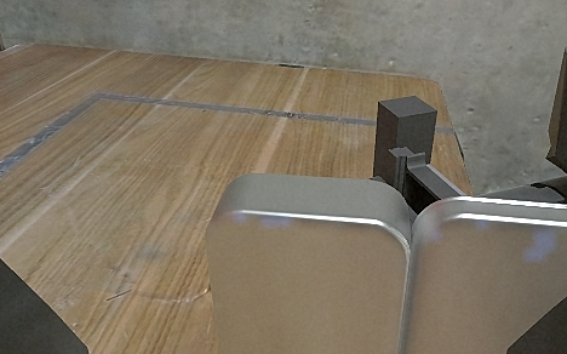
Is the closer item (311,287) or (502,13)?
(311,287)

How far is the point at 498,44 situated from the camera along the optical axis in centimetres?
83.6

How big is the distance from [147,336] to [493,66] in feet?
2.378

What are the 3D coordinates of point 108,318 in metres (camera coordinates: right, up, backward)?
(-0.120, -0.097, -0.357)

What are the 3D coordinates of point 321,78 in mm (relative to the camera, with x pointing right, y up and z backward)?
(62, 160, -850)

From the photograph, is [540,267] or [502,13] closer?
[540,267]

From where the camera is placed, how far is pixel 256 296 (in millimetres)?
152

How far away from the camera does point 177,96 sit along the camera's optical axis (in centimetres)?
74.5

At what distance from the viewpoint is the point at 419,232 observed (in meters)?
0.140

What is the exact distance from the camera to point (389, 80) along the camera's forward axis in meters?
0.856

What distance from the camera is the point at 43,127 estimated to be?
62.8cm

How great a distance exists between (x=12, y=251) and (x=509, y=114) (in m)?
0.776

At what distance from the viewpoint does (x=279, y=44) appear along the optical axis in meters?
0.889

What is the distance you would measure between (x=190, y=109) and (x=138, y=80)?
5.79 inches

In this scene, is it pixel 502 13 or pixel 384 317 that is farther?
pixel 502 13

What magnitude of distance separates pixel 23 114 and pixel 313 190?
24.51 inches

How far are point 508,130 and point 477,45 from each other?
15.9 cm

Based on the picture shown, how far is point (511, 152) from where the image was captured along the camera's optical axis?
91.3 centimetres

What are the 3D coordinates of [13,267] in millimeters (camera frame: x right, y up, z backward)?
(-207, -69, -399)

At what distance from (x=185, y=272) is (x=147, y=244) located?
51 millimetres

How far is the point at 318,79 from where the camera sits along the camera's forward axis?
844 mm
